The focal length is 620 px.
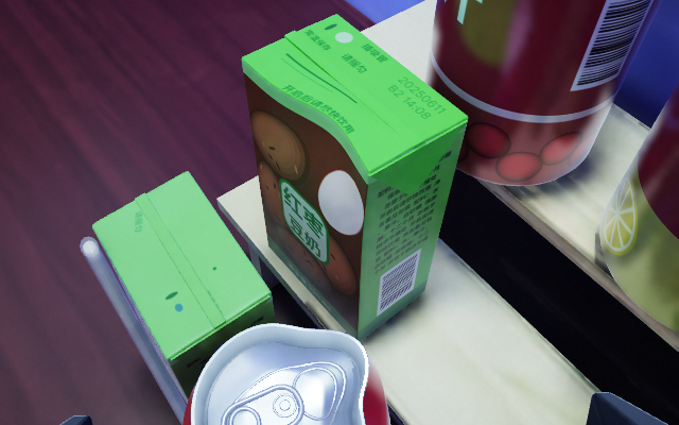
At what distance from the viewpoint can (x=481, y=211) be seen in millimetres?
368

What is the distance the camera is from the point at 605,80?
0.617 ft

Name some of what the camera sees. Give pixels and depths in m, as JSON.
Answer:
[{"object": "small green juice box", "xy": [164, 253], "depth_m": 0.224}, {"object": "green drink carton", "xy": [387, 134], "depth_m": 0.180}]

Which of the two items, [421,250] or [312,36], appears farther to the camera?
[421,250]

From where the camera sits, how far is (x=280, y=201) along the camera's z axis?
0.774 feet

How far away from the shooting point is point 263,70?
19.7 centimetres

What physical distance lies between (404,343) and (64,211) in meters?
0.224

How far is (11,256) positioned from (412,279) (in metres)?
0.233

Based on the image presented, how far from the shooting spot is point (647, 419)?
0.093 meters

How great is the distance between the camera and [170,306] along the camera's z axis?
21.2 centimetres

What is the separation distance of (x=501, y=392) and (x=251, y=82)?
0.150 metres

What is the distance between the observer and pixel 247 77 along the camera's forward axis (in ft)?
0.668

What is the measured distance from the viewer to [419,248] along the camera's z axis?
0.231 metres

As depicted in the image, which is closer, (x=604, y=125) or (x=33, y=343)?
(x=604, y=125)

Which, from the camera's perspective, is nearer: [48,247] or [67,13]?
[48,247]

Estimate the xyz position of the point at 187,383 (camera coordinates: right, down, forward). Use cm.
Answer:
(-5.4, 6.0, 22.1)

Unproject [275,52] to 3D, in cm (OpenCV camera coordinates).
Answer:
(-2.1, -5.2, 20.2)

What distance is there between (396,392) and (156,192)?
0.120 m
